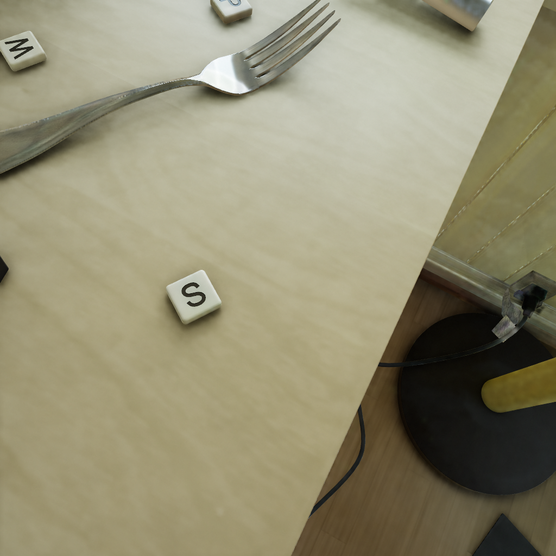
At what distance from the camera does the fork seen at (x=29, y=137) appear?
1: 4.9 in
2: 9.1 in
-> 2: 9.1 in
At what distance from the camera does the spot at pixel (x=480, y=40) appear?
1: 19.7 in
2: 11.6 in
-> 2: 11.6 in
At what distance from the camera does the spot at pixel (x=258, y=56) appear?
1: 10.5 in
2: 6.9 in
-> 1: 10.5 in
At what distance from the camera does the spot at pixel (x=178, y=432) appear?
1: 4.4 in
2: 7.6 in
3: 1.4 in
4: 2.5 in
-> 2: 7.6 in
